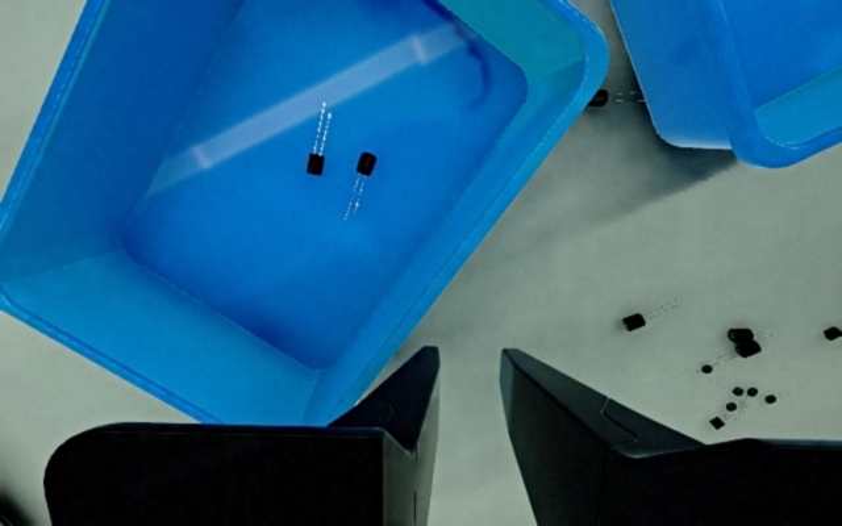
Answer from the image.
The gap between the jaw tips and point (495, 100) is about 11 cm.
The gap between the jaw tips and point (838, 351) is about 20 cm.
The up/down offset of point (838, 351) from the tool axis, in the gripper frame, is 3 cm down.
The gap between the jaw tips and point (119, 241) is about 16 cm.
